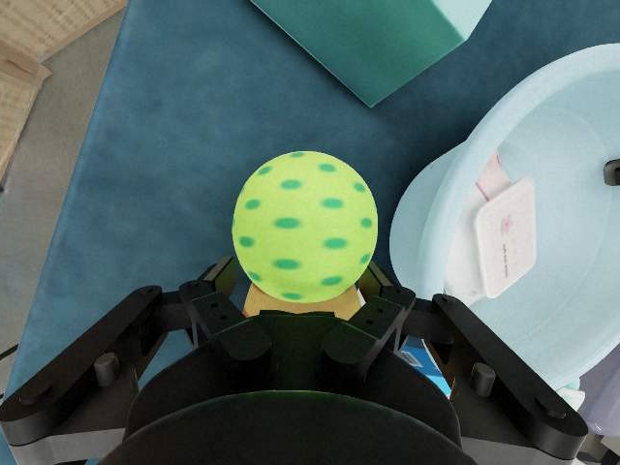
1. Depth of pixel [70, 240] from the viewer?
155 mm
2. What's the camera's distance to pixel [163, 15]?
142 mm
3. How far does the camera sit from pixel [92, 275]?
164 mm
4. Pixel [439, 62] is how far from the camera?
204 mm
